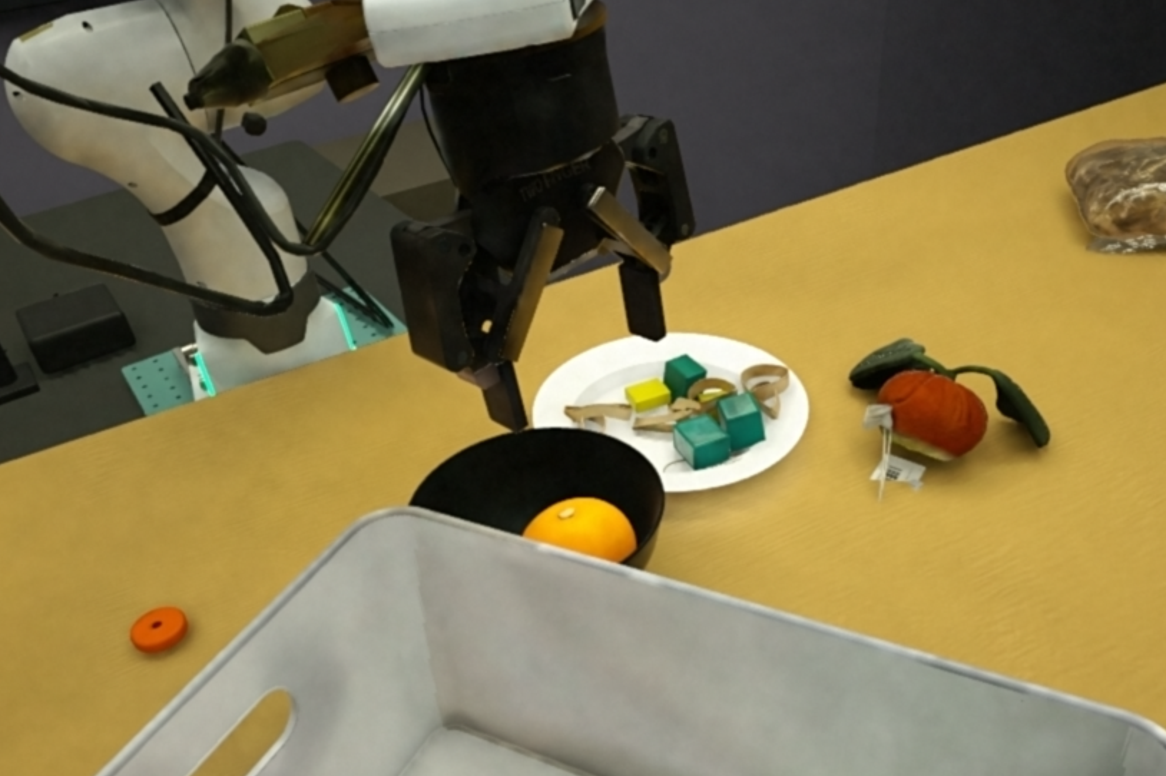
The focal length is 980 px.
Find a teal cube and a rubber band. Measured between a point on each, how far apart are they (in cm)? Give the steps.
Teal cube: pixel (698, 438), depth ≈ 75.3 cm
Rubber band: pixel (682, 404), depth ≈ 80.3 cm
Gap across the image ≈ 3.1 cm
Depth gap = 80.3 − 75.3 = 5.0 cm
Straight-line distance = √(gap across the image² + depth gap²) = √(3.1² + 5.0²) = 5.9 cm
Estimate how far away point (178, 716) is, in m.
0.41
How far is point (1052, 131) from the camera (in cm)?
125.9
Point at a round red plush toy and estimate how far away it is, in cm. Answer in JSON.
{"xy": [926, 401], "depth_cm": 70.5}
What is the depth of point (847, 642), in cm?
40.9
